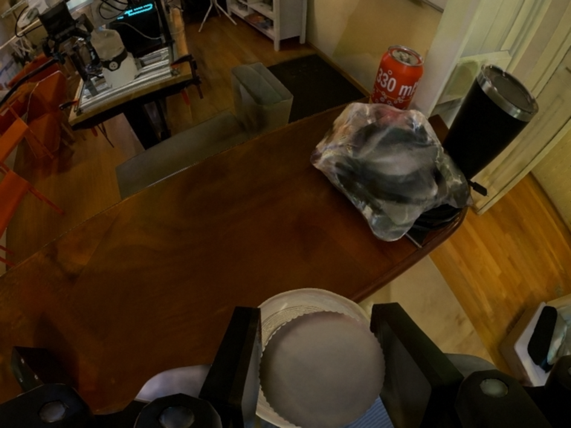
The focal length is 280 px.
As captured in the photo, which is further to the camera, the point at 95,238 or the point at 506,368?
the point at 506,368

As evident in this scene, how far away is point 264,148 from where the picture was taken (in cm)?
38.8

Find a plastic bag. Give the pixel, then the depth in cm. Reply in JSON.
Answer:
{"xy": [418, 174], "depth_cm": 27.9}

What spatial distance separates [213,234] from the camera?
327mm

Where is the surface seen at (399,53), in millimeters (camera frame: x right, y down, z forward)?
(162, -228, 321)

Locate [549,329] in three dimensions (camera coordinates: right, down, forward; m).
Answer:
(1.525, 0.669, 0.964)

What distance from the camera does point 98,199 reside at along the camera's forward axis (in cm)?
156.5

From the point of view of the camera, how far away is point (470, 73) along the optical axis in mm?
346

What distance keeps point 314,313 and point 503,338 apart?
1823 millimetres

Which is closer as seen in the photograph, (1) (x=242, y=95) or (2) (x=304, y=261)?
(2) (x=304, y=261)

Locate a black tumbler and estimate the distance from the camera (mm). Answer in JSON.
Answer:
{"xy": [470, 127], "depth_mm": 277}

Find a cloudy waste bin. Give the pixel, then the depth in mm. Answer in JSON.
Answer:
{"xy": [249, 82], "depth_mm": 1097}

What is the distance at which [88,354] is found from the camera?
0.25 meters

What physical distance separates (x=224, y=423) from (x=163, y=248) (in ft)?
1.05

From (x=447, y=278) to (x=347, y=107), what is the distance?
136.5 cm

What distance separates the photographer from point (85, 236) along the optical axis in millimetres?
322

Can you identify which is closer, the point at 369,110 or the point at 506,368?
the point at 369,110

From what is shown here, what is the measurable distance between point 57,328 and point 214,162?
13.02 inches

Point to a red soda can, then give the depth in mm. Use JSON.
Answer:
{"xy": [396, 68], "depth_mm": 314}

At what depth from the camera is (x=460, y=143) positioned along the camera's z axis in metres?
0.31

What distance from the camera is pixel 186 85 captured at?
1009 millimetres
